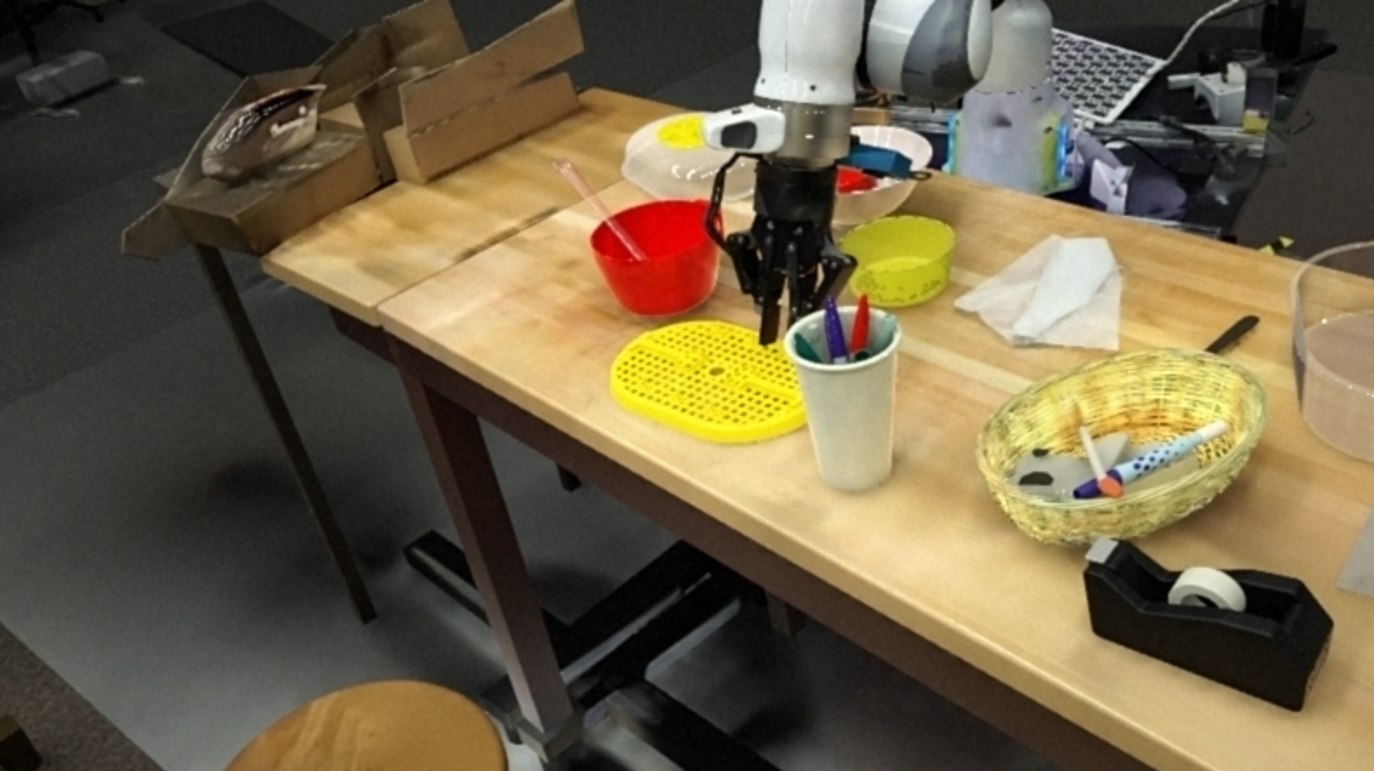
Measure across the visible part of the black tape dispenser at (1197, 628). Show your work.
True size ≈ 7.3 cm
Opposite edges: (1182, 669), (1220, 569)
Size in pixels = sqrt((1220 - 1182)^2 + (669 - 569)^2) = 107 px
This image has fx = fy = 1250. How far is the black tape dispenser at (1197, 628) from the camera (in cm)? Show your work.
Distance = focal length * true size / size in pixels = 1250 * 7.3 / 107 = 85.3 cm
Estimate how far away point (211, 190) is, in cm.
163.3
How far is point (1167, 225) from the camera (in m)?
1.50
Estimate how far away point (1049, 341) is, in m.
1.16
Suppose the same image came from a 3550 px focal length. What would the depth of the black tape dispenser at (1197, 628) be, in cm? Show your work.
Distance = focal length * true size / size in pixels = 3550 * 7.3 / 107 = 242.2 cm
